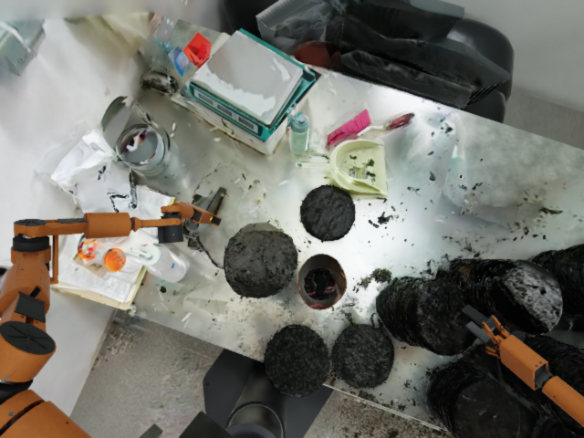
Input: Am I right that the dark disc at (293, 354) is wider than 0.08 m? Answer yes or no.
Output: yes
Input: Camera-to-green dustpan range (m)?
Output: 1.4 m
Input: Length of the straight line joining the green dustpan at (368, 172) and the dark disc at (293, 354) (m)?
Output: 0.7 m
